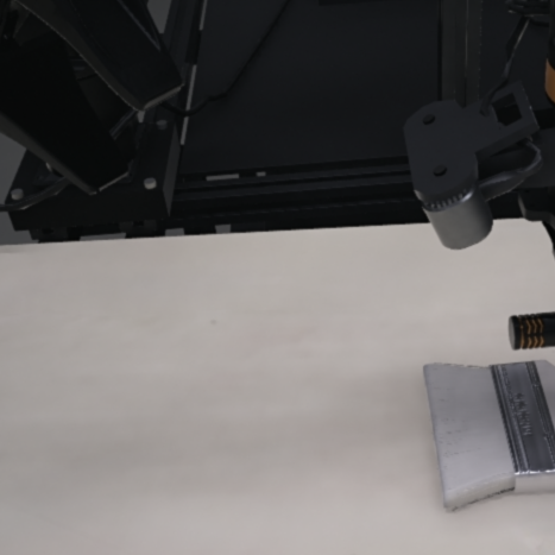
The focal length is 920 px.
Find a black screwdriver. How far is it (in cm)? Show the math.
Location: (552, 327)
Edges: (539, 312), (542, 347)
Size in pixels = sqrt((542 - 539)^2 + (347 - 312)^2) = 35 px
Actual size ≈ 1.9 cm
Depth = focal length * actual size / size in pixels = 920 * 1.9 / 35 = 49.9 cm
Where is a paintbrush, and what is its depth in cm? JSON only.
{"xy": [479, 416], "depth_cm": 53.8}
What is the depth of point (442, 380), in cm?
56.3
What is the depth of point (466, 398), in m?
0.55
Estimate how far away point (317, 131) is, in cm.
87.2
